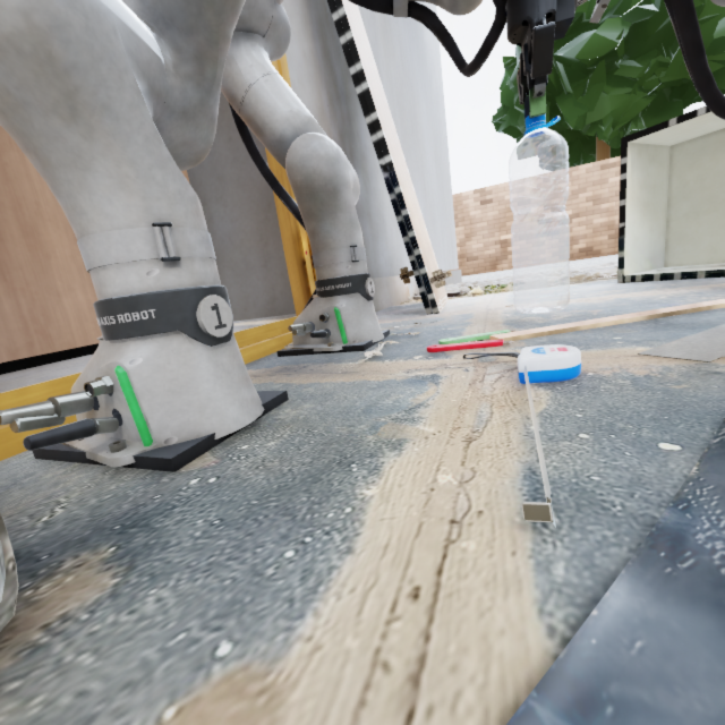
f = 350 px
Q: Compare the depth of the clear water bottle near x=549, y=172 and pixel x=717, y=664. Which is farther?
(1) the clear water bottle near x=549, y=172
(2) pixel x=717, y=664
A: (1)
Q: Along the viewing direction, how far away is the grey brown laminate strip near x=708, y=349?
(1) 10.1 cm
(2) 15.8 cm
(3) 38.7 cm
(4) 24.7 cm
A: (3)
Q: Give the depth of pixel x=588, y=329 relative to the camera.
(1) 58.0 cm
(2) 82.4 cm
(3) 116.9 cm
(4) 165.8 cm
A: (1)
